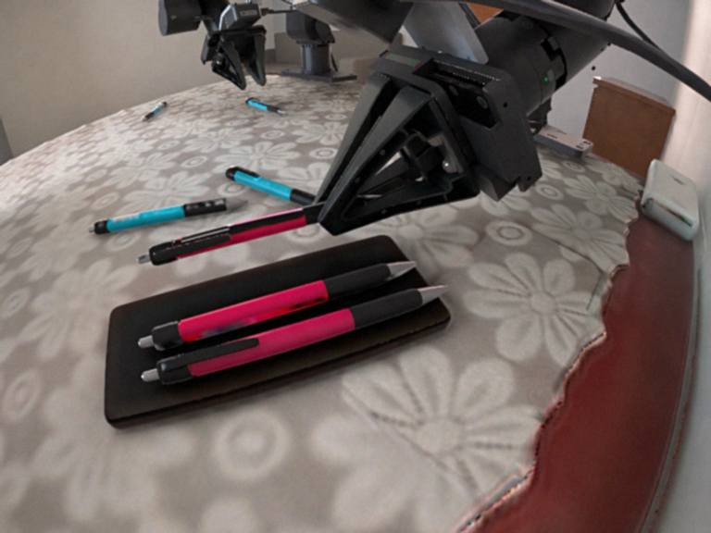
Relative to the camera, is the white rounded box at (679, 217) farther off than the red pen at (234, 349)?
Yes.
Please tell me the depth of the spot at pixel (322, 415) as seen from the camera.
129 millimeters.
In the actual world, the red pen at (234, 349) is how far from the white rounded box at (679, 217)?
379 millimeters.
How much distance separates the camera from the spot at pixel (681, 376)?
129 millimeters.
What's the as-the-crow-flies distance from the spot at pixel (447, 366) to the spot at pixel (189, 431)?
114 millimeters.
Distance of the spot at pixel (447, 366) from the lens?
147 millimeters.
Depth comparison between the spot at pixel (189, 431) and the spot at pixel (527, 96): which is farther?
The spot at pixel (527, 96).
